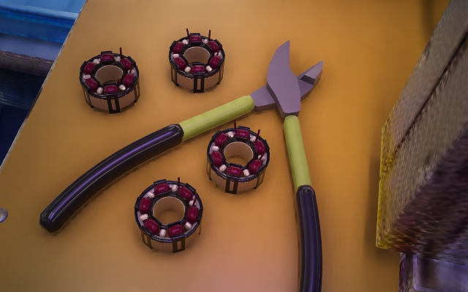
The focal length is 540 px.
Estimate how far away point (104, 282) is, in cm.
20.8
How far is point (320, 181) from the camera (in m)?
0.240
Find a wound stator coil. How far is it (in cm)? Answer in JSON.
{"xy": [106, 95], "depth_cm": 23.9}
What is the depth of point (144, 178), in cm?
23.4
